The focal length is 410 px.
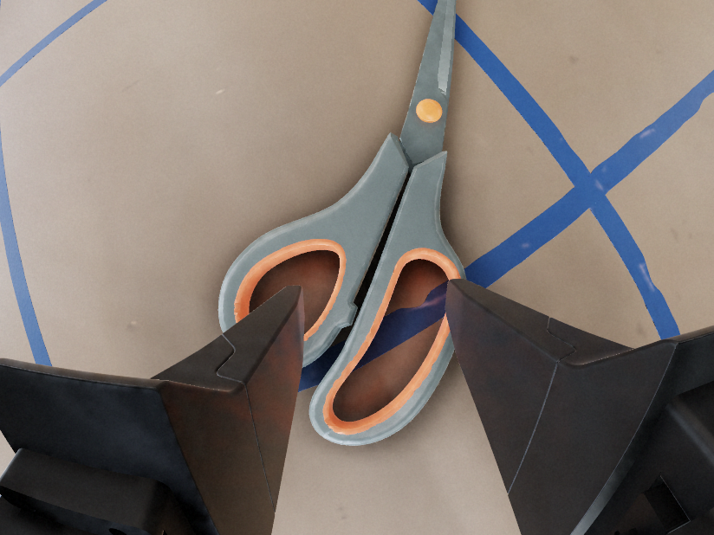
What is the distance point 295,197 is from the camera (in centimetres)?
14.9

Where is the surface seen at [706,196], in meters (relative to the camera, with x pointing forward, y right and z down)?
(0.140, 0.164, -0.027)

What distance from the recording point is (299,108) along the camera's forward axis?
154 millimetres

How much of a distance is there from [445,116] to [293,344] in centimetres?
10.2

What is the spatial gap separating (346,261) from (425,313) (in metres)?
0.034

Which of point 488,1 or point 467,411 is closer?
point 467,411

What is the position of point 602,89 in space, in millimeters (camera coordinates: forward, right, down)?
(149, 113, -76)

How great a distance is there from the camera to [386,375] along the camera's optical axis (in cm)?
13.9

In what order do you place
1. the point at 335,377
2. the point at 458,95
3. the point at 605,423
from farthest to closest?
the point at 458,95, the point at 335,377, the point at 605,423

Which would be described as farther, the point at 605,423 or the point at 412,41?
the point at 412,41

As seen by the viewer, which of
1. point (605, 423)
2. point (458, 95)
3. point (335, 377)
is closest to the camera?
point (605, 423)

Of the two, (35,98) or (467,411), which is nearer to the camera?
(467,411)

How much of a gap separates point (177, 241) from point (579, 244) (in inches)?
6.14

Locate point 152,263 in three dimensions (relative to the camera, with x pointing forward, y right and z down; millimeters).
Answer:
(148, -81, 0)

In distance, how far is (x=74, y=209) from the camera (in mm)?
154

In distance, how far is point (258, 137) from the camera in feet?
0.502

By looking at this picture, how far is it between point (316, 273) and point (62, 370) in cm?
11.3

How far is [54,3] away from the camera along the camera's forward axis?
0.176 m

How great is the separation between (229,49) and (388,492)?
0.195 metres

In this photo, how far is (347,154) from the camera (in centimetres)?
15.0

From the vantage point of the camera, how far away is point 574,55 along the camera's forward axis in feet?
0.498

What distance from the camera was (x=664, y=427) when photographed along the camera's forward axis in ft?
0.131

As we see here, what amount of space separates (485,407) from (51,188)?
0.660 feet
